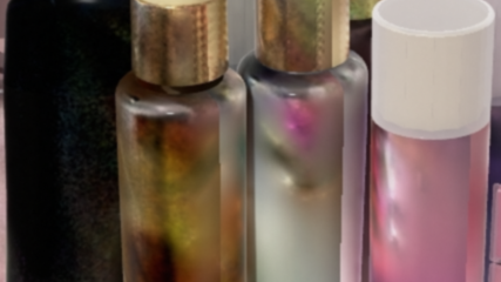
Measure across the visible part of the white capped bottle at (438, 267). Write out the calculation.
Actual size: about 4.8 cm
Endpoints: (369, 265), (484, 269)
Size in the image = sqrt((484 - 369)^2 + (269 - 265)^2) = 115 px
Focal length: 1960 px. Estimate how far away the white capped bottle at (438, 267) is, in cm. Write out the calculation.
Distance from the camera = focal length * actual size / size in the image = 1960 * 4.8 / 115 = 81.8 cm
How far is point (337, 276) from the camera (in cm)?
85.2
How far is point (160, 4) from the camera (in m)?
0.779
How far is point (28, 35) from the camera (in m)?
0.840
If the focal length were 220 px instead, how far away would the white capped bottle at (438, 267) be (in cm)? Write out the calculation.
Distance from the camera = focal length * actual size / size in the image = 220 * 4.8 / 115 = 9.2 cm
